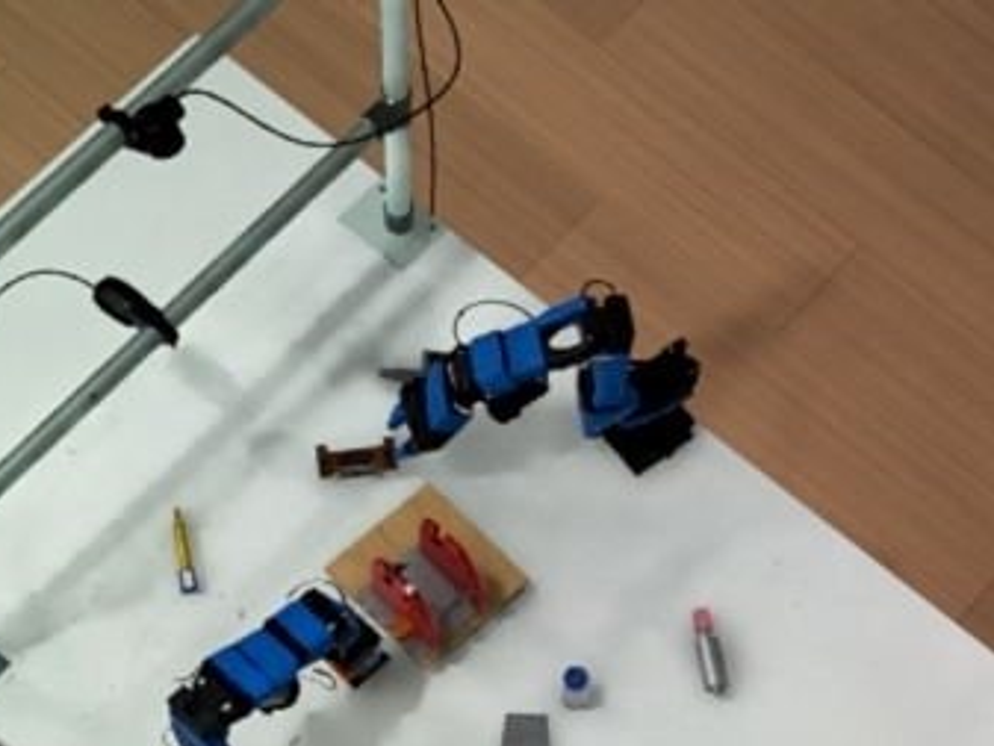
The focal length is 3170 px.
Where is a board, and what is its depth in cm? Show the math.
Location: (482, 552)
Endpoints: (377, 525), (480, 627)
Apparent size = sqrt((480 - 377)**2 + (627 - 525)**2) = 145 px
Physical size ~ 15.3 cm
Distance = focal length * physical size / apparent size = 3170 * 15.3 / 145 = 334.5 cm
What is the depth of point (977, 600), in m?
4.136
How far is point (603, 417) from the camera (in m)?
3.230
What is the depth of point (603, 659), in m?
3.239
